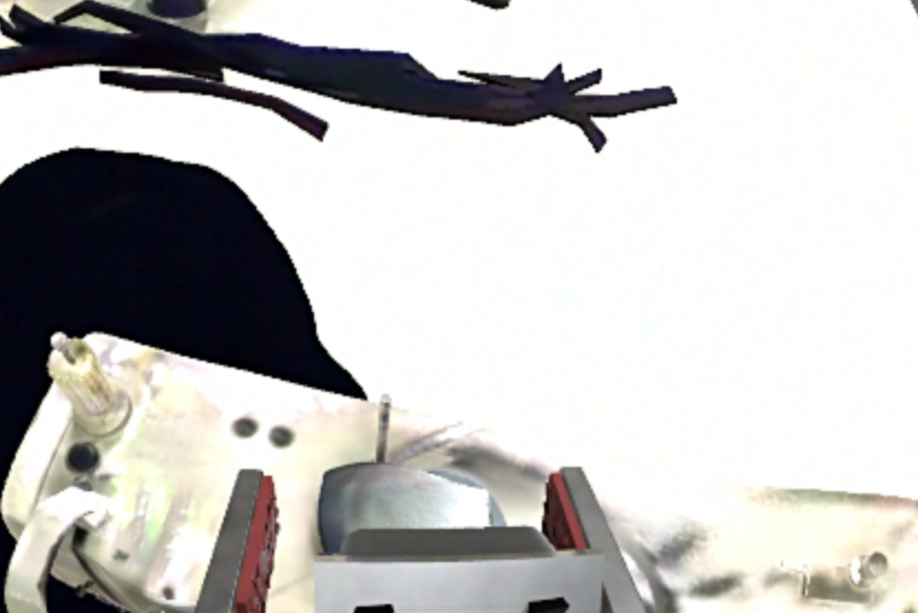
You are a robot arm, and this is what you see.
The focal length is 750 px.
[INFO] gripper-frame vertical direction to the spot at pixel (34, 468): down
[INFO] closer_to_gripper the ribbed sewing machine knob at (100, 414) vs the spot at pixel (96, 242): ribbed sewing machine knob at (100, 414)
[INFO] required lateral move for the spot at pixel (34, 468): left
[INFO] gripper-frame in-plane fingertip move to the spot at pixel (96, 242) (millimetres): 210 to the left and 53 down
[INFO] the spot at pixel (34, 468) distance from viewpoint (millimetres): 205
